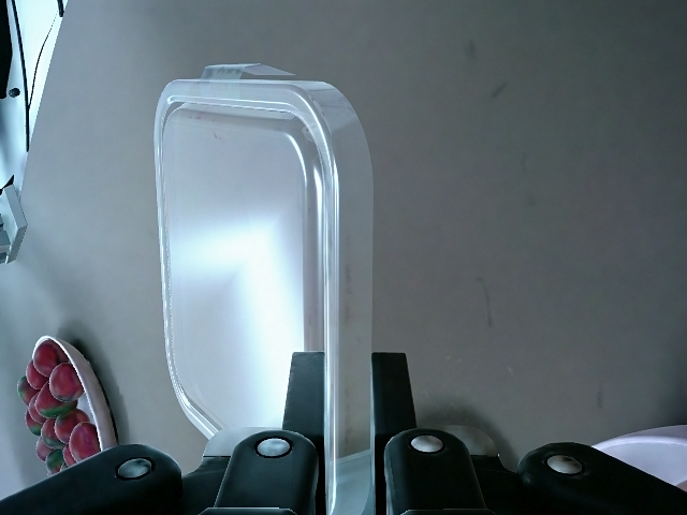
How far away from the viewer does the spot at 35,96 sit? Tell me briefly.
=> Roughly 68.7 centimeters.
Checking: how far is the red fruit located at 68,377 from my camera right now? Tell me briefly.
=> It's roughly 65.0 centimeters from the lens.
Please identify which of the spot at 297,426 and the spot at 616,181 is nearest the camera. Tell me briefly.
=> That's the spot at 297,426.
